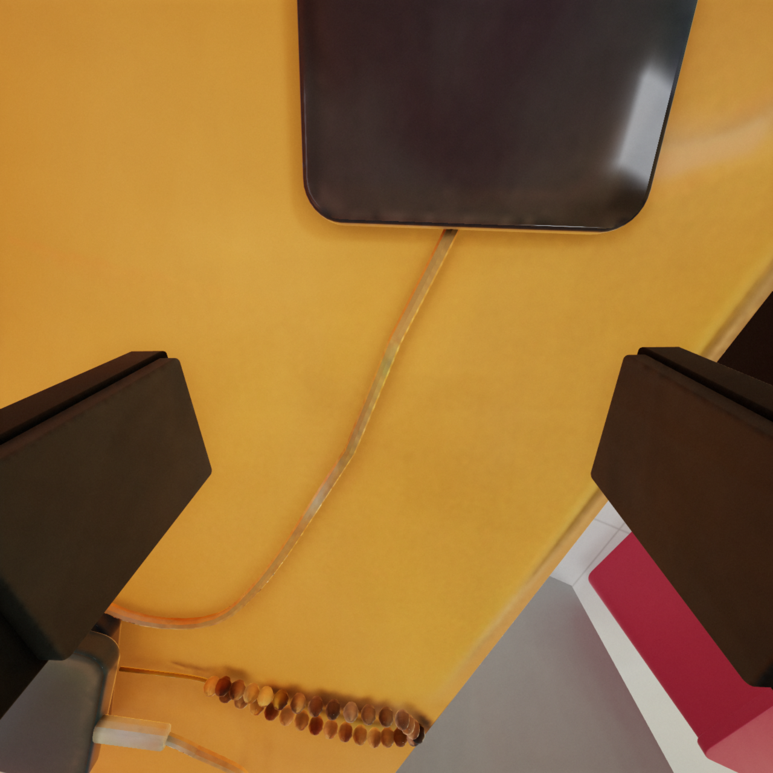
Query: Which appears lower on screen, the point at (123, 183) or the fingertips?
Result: The fingertips
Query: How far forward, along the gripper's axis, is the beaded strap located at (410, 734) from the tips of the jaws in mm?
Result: Approx. 12 millimeters
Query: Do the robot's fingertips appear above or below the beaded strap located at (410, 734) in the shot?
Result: Above
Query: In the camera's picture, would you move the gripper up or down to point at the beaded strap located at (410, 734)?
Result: Down
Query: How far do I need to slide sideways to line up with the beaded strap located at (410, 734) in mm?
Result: Right: 8 millimeters
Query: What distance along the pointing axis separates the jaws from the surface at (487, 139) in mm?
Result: Approx. 33 millimeters
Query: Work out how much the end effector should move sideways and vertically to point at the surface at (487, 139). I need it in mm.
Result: Right: 19 millimeters; up: 51 millimeters
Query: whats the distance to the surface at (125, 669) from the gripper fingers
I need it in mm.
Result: Approx. 172 millimeters
